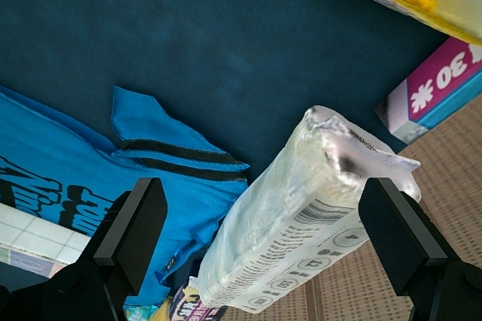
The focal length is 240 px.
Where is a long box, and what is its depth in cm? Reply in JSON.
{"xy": [410, 109], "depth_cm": 17.5}
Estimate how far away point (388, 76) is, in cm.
19.5
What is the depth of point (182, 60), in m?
0.197
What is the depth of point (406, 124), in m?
0.175
